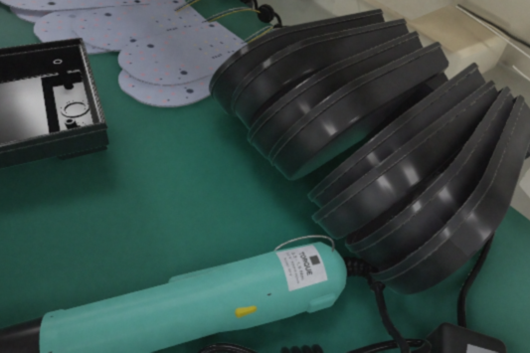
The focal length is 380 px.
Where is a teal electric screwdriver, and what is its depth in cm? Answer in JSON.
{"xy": [172, 311], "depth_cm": 20.7}
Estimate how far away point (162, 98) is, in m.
0.377
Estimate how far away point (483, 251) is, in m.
0.329
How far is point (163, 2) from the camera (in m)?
0.502
